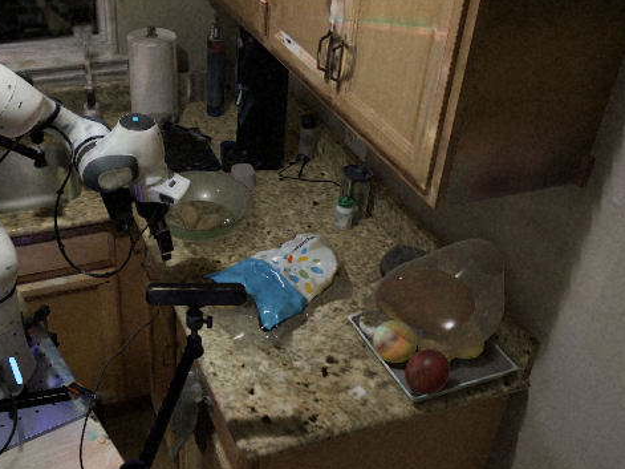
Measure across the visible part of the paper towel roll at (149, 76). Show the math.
Real size ≈ 15.7 cm
Edge pixels: (130, 78), (177, 75)
Size in pixels = √((177 − 130)² + (78 − 75)²) = 47 px
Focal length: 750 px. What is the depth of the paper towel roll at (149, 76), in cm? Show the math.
Distance = focal length × real size / size in pixels = 750 × 15.7 / 47 = 250.5 cm
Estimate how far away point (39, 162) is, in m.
1.869
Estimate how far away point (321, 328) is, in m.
1.740
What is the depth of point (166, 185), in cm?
154.3
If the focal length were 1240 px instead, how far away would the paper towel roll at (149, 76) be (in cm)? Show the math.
Distance = focal length × real size / size in pixels = 1240 × 15.7 / 47 = 414.2 cm
